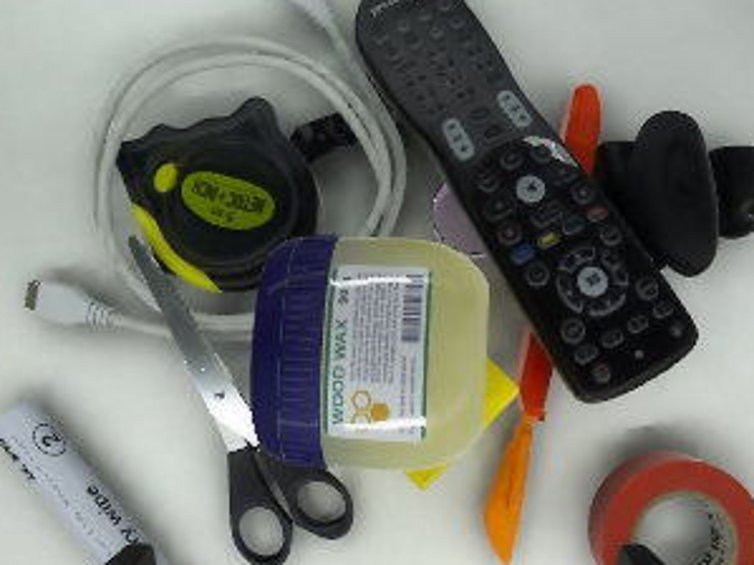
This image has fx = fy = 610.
(1) Any idea how wide the rounded container is in mm?
Solution: It's about 67 mm across.
(2) Quick one: depth of the black scissors in mm?
Solution: Looks like 241 mm.
